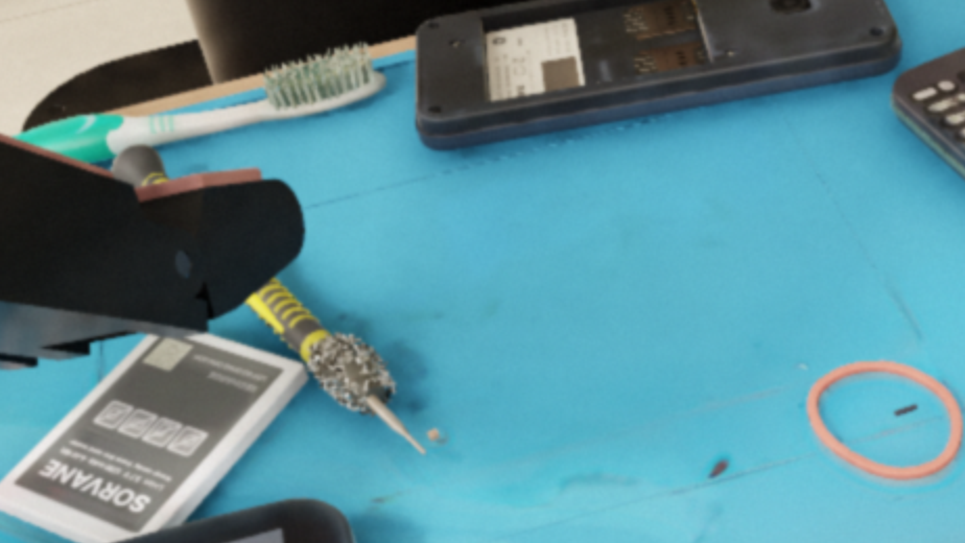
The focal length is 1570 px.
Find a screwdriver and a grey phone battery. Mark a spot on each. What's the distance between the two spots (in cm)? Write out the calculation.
Screwdriver: at (351, 372), depth ≈ 32.2 cm
Grey phone battery: at (109, 470), depth ≈ 31.6 cm
Gap in the image plane ≈ 5.2 cm
Depth gap = 32.2 - 31.6 = 0.6 cm
Straight-line distance = √(gap in the image plane² + depth gap²) = √(5.2² + 0.6²) = 5.2 cm
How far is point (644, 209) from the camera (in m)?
0.367
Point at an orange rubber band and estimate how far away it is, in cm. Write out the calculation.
Pixel: (813, 416)
Edge pixels: (815, 382), (956, 453)
Size in the image = √((956 - 815)² + (453 - 382)²) = 158 px
Actual size ≈ 3.1 cm
Depth = focal length · actual size / size in the image = 1570 · 3.1 / 158 = 30.8 cm
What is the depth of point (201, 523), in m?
0.288
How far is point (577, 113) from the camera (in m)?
0.390
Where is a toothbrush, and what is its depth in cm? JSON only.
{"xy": [331, 74], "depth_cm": 41.5}
